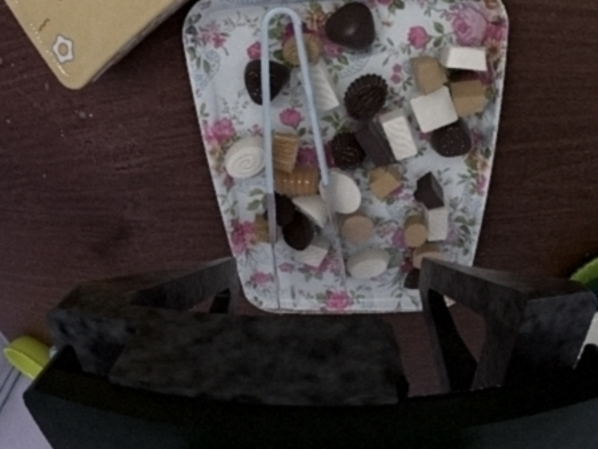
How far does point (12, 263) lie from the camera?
0.459m

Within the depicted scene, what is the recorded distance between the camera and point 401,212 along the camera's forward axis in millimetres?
320

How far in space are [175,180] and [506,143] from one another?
278 mm

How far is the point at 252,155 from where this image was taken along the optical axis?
0.930ft

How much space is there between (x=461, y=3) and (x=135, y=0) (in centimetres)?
20.3

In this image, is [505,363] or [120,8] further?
[120,8]

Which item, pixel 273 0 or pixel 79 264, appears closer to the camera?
pixel 273 0

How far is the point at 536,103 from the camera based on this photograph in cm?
24.8

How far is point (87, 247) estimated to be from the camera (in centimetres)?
40.5

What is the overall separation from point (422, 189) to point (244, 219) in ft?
0.501

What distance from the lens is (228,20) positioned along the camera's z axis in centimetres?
23.6

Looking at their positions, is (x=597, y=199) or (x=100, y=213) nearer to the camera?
(x=597, y=199)

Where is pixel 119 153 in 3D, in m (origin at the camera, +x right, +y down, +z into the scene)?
(-0.160, -0.058, 0.320)

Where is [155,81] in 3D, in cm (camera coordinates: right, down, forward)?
(-11.2, -10.6, 27.4)

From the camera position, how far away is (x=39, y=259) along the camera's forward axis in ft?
1.440

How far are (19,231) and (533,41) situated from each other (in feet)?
1.875

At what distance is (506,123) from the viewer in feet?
0.861
